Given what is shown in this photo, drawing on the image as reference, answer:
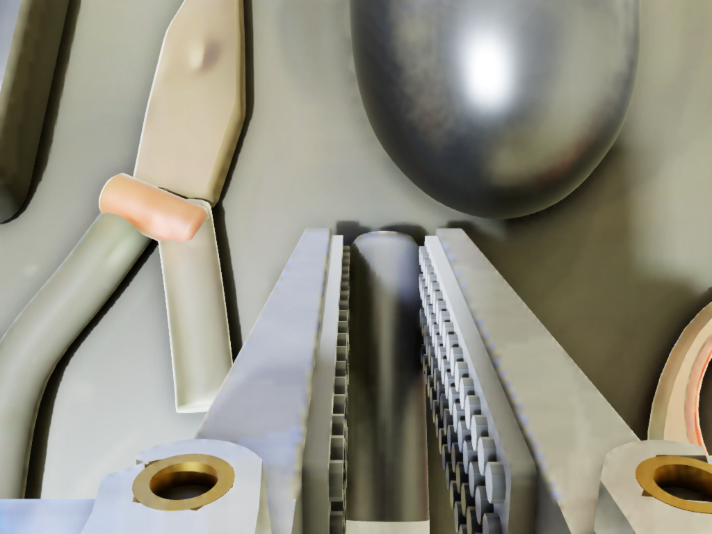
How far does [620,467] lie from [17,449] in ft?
0.382

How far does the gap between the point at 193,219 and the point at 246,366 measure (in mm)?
72

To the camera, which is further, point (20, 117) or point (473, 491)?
point (20, 117)

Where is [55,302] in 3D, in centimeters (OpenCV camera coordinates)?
(-5.5, 0.6, 13.5)

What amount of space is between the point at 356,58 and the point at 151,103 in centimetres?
4.2

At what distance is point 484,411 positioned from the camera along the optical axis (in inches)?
2.61

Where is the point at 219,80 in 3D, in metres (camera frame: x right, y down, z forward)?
(-0.028, -0.038, 0.149)

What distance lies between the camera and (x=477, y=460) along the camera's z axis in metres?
0.070

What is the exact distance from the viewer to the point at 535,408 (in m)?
0.063

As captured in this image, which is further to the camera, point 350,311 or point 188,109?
point 188,109

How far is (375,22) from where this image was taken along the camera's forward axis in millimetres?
139

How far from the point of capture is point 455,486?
0.265 feet

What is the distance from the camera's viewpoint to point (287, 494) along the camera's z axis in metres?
0.051

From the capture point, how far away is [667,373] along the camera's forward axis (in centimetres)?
13.3

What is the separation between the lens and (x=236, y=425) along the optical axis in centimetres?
6.0

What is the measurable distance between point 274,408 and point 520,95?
84 millimetres

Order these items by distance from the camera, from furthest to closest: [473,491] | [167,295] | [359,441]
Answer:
[167,295] > [359,441] > [473,491]
